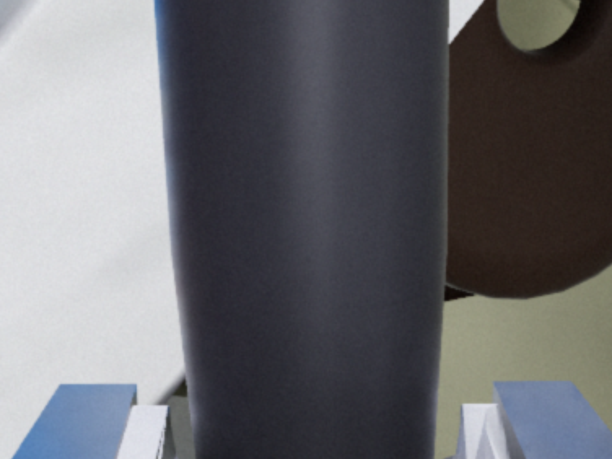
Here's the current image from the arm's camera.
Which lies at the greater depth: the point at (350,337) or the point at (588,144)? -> the point at (588,144)
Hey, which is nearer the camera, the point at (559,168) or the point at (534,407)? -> the point at (534,407)
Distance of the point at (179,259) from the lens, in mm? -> 58 mm
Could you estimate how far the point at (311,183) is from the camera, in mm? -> 53 mm
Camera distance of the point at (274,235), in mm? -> 54 mm
